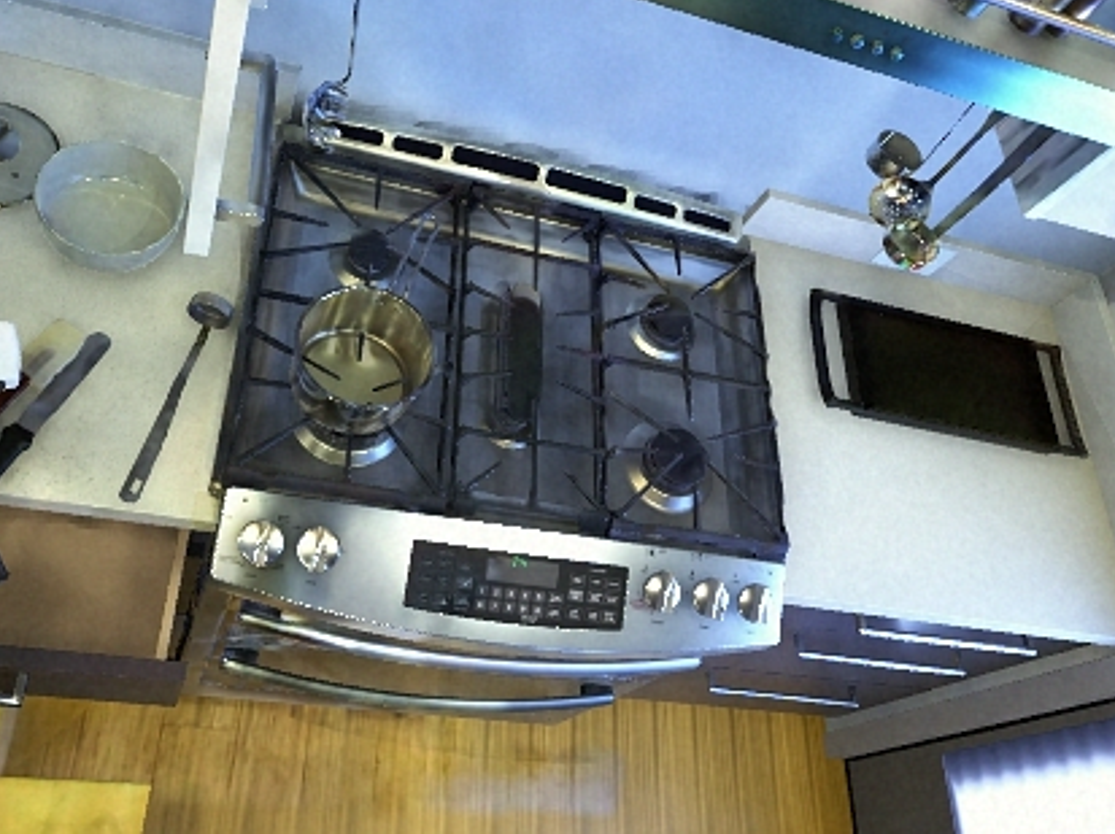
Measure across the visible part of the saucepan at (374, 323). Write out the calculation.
Real span ~ 16.1 cm
Edge pixels: (297, 322), (428, 324)
Span in pixels = sqrt((428 - 297)**2 + (324 - 322)**2) = 131 px
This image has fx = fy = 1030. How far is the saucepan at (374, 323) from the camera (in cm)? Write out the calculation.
Depth = focal length * real span / span in pixels = 1030 * 16.1 / 131 = 126.6 cm
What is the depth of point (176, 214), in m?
1.360
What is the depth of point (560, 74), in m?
1.471
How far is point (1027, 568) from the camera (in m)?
1.626
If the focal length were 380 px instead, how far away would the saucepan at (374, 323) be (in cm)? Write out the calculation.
Depth = focal length * real span / span in pixels = 380 * 16.1 / 131 = 46.7 cm
